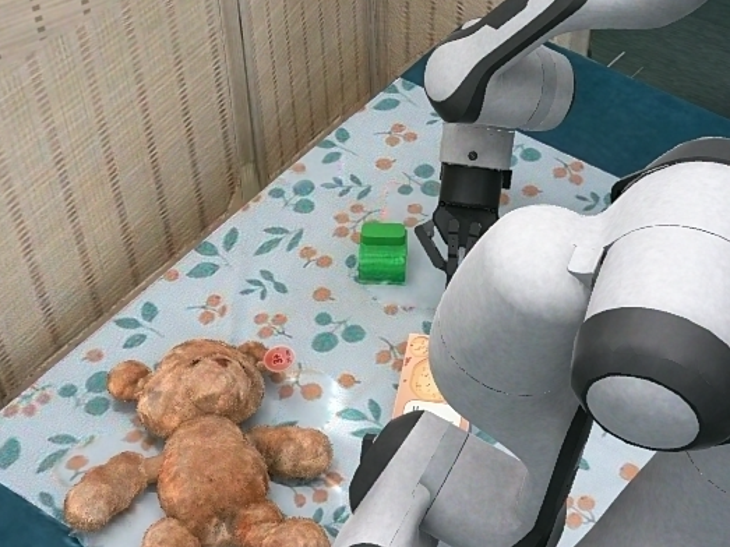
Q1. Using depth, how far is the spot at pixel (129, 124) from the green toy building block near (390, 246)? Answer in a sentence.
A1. The distance is about 0.47 m.

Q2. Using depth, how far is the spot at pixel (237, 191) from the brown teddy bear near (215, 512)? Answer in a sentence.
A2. The distance is about 0.83 m.

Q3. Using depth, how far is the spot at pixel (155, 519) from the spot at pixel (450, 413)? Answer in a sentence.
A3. The distance is about 0.37 m.

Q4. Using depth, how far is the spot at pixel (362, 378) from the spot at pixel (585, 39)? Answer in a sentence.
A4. The distance is about 0.88 m.

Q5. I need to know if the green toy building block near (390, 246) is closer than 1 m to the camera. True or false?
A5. false

